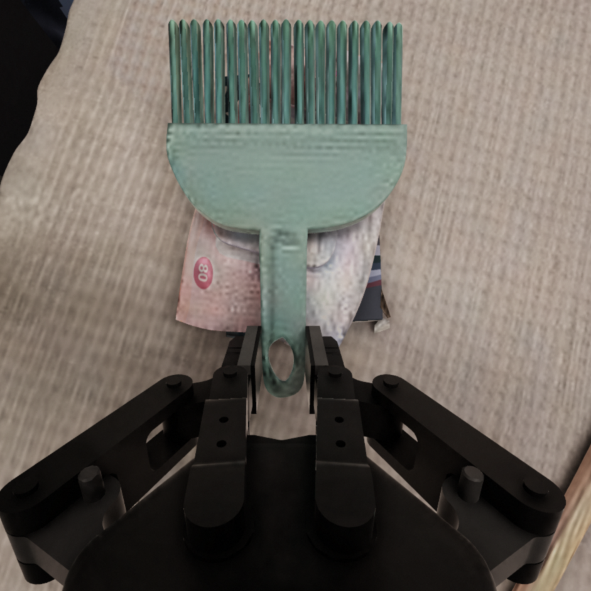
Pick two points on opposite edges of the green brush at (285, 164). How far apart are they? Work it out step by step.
True size ~ 18.5 cm
Opposite edges: (284, 397), (287, 20)
Apparent size = sqrt((287 - 284)**2 + (397 - 20)**2) = 377 px
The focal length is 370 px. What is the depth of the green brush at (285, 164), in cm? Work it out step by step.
Distance = focal length * true size / apparent size = 370 * 18.5 / 377 = 18.2 cm
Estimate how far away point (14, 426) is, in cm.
22.9
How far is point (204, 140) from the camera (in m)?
0.179
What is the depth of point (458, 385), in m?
0.230
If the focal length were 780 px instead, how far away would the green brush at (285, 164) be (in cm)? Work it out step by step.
Distance = focal length * true size / apparent size = 780 * 18.5 / 377 = 38.3 cm
